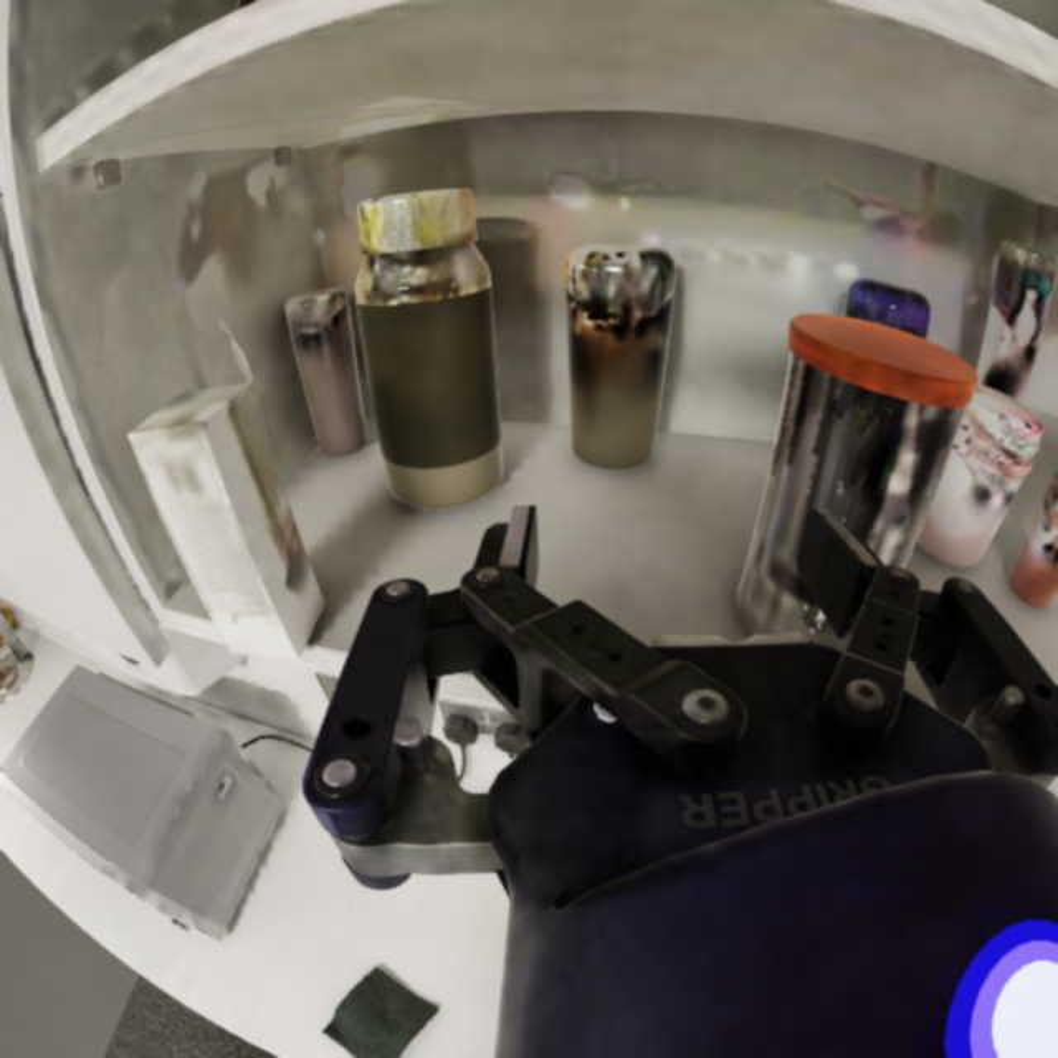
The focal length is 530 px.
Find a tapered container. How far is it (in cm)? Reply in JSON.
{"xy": [627, 283], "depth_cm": 26.8}
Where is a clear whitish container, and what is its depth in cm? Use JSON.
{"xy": [194, 384], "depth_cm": 14.5}
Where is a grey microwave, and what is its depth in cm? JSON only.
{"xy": [149, 804], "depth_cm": 52.7}
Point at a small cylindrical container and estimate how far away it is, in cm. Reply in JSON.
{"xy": [339, 430], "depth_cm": 36.6}
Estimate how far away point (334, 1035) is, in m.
0.464
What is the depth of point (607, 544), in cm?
28.3
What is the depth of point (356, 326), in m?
0.391
